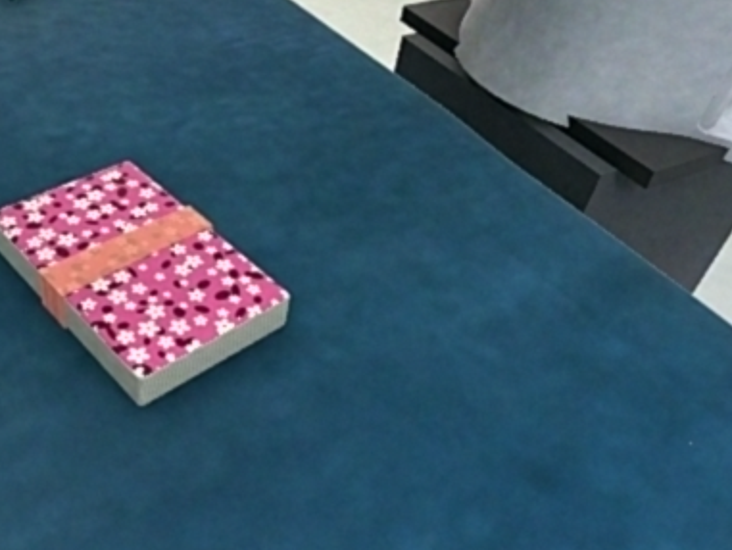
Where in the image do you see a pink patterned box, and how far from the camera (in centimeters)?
(143, 287), 24.8 centimeters

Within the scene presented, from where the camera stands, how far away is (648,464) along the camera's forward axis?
0.254 meters

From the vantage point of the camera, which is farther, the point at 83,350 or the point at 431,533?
the point at 83,350

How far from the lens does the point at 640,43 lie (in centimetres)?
37.7

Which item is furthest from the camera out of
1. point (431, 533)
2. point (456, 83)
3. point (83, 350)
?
point (456, 83)

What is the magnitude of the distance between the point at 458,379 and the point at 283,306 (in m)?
0.059

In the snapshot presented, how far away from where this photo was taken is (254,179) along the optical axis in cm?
32.8

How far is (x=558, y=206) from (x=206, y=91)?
16.1 centimetres

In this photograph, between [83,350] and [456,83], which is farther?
[456,83]

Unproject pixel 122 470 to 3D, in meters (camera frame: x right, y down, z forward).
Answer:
(-0.068, 0.054, 0.213)

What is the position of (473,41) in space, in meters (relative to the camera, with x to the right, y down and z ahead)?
(0.047, -0.113, 0.423)

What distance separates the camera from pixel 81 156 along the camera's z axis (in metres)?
0.320

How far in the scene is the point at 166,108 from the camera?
1.174 ft

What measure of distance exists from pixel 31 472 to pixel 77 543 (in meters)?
0.026

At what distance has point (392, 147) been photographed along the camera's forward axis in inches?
14.31

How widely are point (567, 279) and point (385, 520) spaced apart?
0.130m

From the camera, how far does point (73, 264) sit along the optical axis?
24.9cm

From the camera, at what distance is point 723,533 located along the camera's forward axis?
241 millimetres
